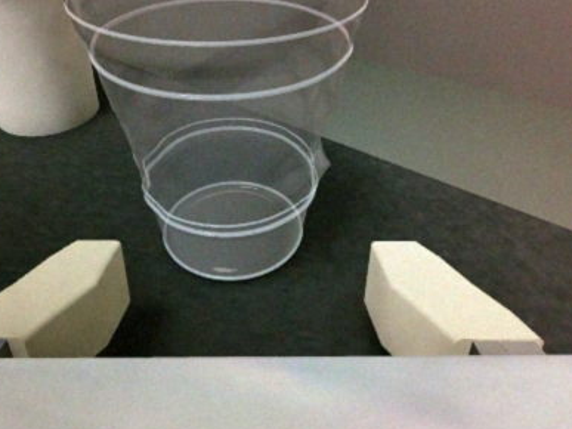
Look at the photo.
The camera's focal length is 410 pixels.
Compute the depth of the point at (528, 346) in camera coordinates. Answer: The distance from the camera to the point at (528, 346) is 9.2 centimeters.
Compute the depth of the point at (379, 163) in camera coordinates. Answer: The distance from the camera to the point at (379, 163) is 23.9 centimeters.
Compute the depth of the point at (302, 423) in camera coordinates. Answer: The distance from the camera to the point at (302, 423) is 6.4 centimeters.
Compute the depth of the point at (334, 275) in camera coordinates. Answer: The distance from the camera to the point at (334, 275) is 17.6 centimeters.
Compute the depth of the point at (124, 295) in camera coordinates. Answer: The distance from the camera to the point at (124, 295) is 12.9 centimeters.
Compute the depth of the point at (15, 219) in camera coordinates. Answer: The distance from the camera to the point at (15, 219) is 19.1 centimeters.
